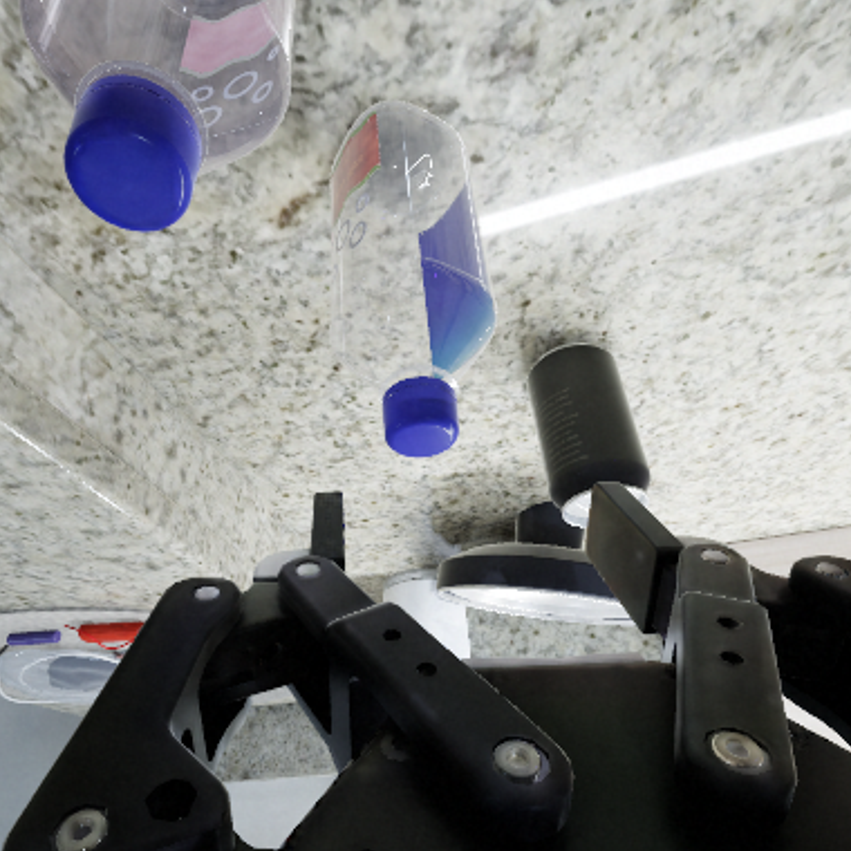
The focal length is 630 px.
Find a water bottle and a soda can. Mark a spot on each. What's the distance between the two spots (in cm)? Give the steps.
Water bottle: at (381, 178), depth ≈ 27.0 cm
Soda can: at (581, 433), depth ≈ 40.9 cm
Gap in the image plane ≈ 16.8 cm
Depth gap = 40.9 − 27.0 = 13.9 cm
Straight-line distance = √(gap in the image plane² + depth gap²) = √(16.8² + 13.9²) = 21.8 cm
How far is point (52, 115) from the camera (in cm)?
30.8
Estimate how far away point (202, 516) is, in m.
0.52
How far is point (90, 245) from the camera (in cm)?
37.4
